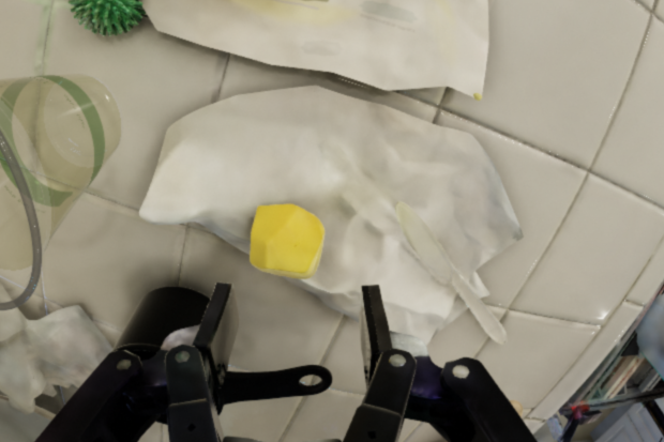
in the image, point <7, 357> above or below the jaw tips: below
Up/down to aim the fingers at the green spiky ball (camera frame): up
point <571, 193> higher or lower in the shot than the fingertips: higher
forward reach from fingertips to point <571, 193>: 7 cm
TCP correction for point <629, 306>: right: 27 cm; down: 9 cm
